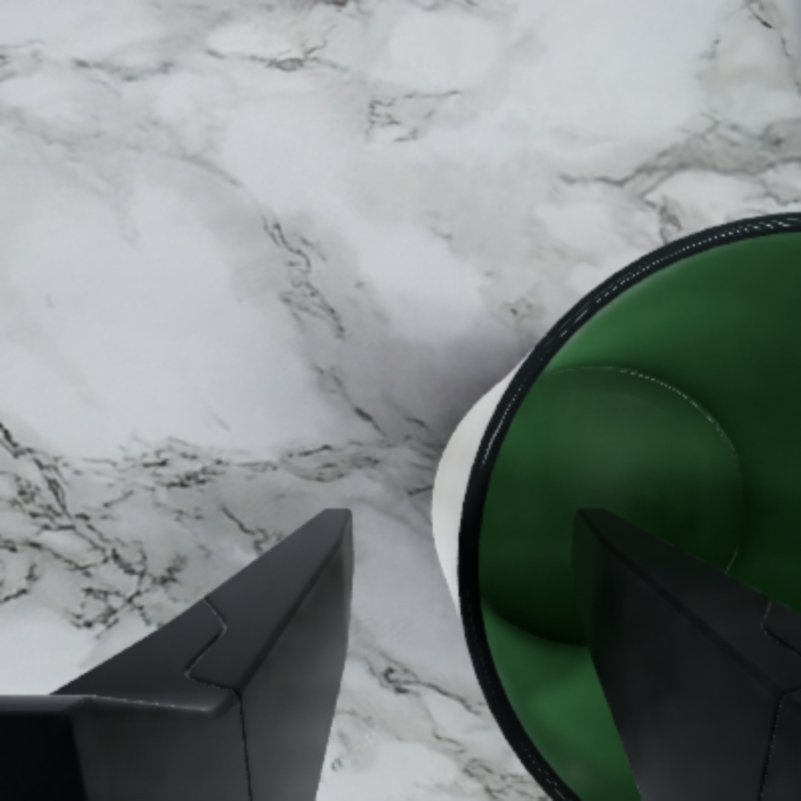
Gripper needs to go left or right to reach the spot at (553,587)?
Right.
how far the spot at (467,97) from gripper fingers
0.158 meters.
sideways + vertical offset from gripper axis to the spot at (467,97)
Right: 0.009 meters / up: 0.072 meters.
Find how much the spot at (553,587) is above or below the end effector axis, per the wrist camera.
Down: 0.064 meters.
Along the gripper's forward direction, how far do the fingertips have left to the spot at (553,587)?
0.084 meters.
